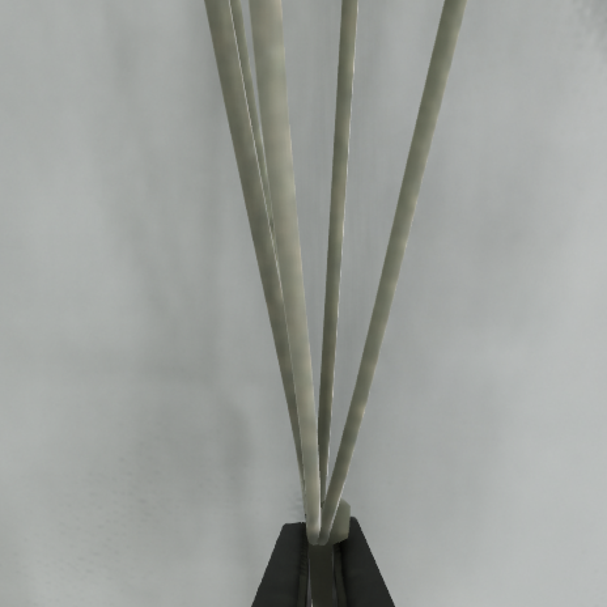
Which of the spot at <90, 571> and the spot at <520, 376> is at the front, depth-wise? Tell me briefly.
The spot at <520, 376>, by the look of it.
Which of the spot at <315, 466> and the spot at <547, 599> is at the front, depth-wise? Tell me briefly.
The spot at <315, 466>, by the look of it.
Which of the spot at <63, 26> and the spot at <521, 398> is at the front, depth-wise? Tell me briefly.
The spot at <63, 26>, by the look of it.
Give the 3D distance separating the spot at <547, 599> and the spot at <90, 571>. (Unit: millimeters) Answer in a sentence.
I get 139mm.
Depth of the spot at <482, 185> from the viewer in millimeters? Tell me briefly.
Estimated at 106mm.
